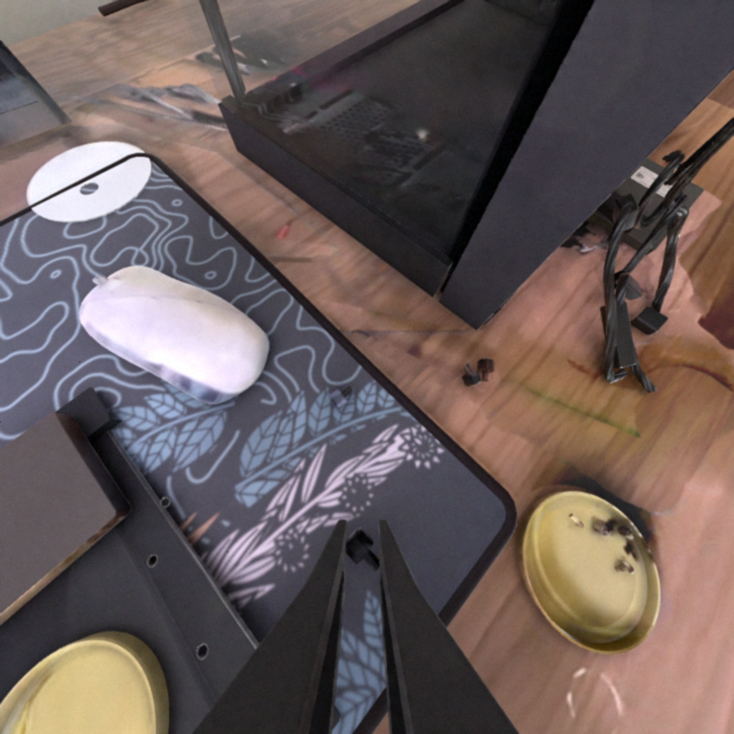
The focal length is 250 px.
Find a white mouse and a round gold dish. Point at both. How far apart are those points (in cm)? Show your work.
White mouse: at (218, 339), depth ≈ 13.8 cm
Round gold dish: at (573, 599), depth ≈ 12.7 cm
Offset in the image plane ≈ 23.3 cm
Depth offset = 13.8 − 12.7 = 1.1 cm
Total distance = √(offset in the image plane² + depth offset²) = √(23.3² + 1.1²) = 23.3 cm
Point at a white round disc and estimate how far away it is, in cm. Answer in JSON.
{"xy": [107, 201], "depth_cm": 20.3}
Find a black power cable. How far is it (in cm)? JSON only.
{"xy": [621, 334], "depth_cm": 15.8}
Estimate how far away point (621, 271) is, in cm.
17.3
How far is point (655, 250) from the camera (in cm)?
20.5
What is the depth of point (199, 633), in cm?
11.0
